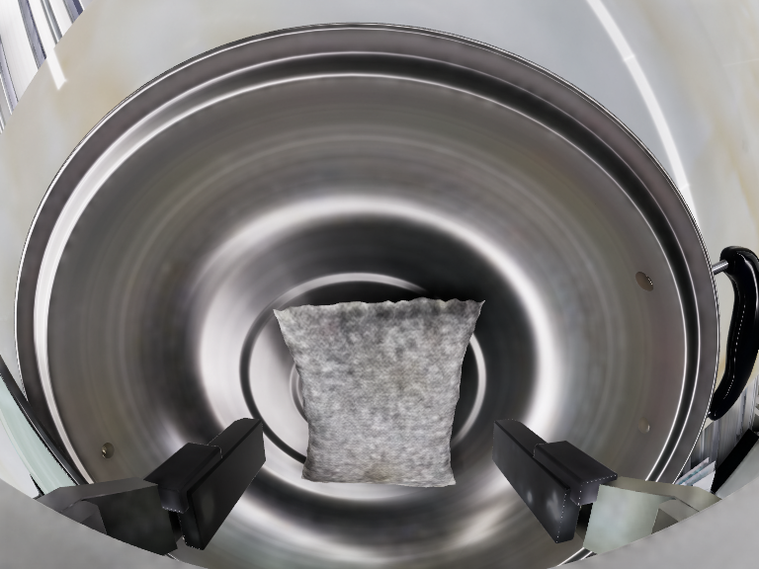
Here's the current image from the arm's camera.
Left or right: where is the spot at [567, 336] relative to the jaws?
That's right.

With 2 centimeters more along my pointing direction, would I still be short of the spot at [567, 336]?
Yes

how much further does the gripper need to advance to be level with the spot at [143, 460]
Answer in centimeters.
3.2 centimeters in the pointing direction.

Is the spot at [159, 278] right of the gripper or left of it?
Left.

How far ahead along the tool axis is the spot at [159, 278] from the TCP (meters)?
Roughly 0.017 meters.

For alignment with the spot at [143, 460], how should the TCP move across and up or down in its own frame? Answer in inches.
Shift 5.1 inches to the left and 1.4 inches down.

